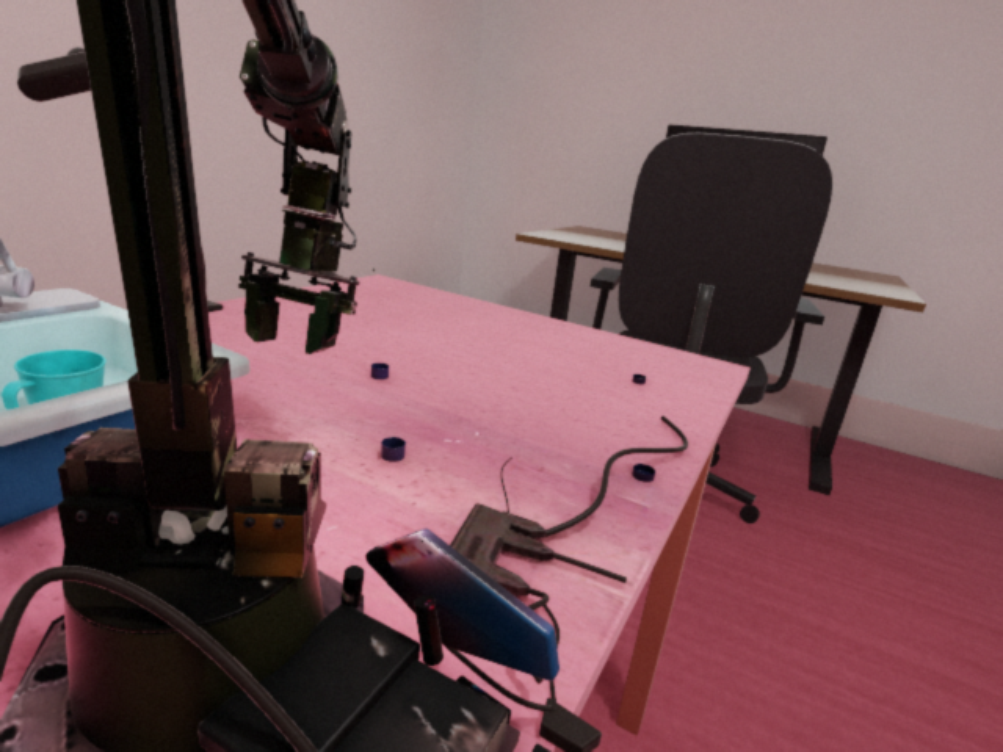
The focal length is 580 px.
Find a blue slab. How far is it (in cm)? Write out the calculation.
Pixel: (423, 561)
Edges: (369, 551), (526, 673)
Size in pixels = √((526 - 369)² + (673 - 551)²) = 199 px
Real size ≈ 10.0 cm
Distance from the camera = focal length · real size / size in pixels = 580 · 10.0 / 199 = 29.1 cm
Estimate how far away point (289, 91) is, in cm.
35.7
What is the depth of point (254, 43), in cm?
37.1
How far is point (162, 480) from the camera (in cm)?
23.9
